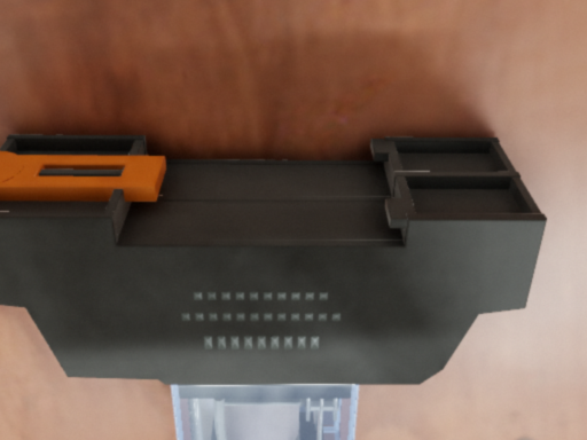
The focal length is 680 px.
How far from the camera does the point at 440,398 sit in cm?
13.1

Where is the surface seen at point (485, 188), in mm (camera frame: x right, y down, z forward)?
(26, -4, 92)

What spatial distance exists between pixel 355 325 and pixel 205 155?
0.113 ft

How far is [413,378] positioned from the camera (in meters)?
0.10

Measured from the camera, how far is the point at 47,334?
0.300 feet

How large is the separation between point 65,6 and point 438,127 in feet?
0.18

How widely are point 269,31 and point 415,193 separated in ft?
0.10

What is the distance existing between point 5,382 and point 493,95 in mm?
100

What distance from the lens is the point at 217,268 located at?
0.09 m

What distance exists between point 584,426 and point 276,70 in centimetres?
9.4

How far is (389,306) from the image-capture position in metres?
0.09

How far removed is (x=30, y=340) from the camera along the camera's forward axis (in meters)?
0.12

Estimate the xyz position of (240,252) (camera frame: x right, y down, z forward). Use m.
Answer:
(-0.007, 0.004, 0.085)

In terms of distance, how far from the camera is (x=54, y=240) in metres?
0.08

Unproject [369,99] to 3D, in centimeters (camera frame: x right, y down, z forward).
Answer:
(1.1, -1.8, 9.9)

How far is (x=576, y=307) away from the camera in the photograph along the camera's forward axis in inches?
4.71

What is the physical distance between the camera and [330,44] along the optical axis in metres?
0.10
